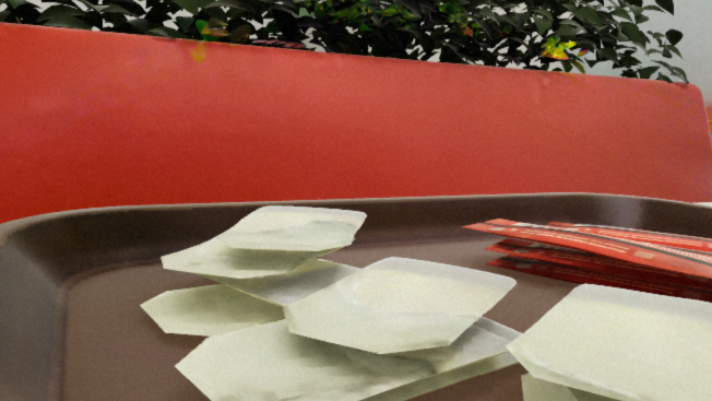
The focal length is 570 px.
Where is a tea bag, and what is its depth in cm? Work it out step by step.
Pixel: (283, 220)
Edge pixels: (229, 228), (359, 228)
Apparent size = 359 - 229 = 130 px
Real size ≈ 3.7 cm
Depth = focal length · real size / apparent size = 570 · 3.7 / 130 = 16.2 cm
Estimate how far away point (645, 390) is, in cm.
8.6
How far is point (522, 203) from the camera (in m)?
0.289
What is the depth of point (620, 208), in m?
0.303
